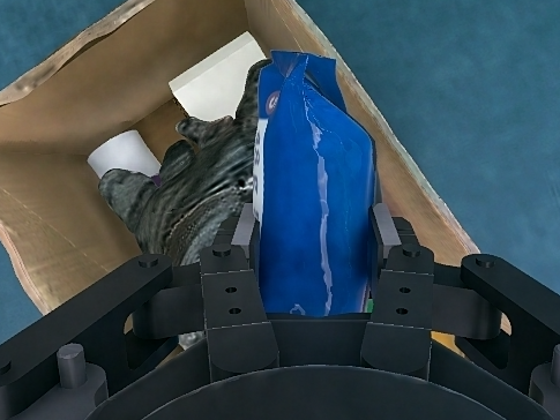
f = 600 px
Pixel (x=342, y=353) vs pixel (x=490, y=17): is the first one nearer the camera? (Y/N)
Y

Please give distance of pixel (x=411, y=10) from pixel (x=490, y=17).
5.0cm

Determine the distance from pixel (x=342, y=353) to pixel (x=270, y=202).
7.0cm

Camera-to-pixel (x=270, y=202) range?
18.0cm

